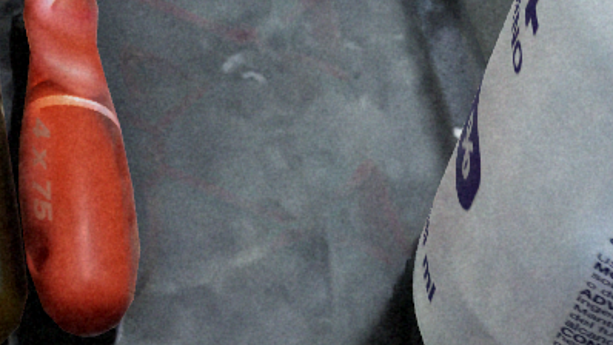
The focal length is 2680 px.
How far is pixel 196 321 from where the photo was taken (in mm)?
666

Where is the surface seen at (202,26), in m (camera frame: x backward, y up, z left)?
(-0.702, 0.038, 0.027)

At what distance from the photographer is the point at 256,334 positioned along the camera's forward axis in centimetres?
66.6

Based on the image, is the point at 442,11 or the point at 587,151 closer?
the point at 587,151

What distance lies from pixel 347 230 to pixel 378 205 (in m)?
0.01

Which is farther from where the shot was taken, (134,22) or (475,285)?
(134,22)

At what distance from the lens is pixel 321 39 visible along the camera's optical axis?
2.313ft

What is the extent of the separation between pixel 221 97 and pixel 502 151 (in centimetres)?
14.4

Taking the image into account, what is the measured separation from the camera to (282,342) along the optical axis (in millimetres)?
666

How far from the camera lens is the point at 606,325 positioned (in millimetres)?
579

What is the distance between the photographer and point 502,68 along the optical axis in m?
0.56

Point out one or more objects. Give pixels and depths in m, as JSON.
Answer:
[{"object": "orange screwdriver", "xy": [93, 180], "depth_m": 0.648}]

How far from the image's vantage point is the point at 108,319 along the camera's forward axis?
64.1 centimetres

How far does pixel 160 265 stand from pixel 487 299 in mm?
100

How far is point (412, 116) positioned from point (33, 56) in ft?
0.33

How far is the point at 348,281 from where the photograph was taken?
0.68 meters

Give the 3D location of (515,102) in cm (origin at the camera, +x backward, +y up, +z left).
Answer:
(-55.1, 1.4, -4.3)

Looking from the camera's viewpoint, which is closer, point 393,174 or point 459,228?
point 459,228
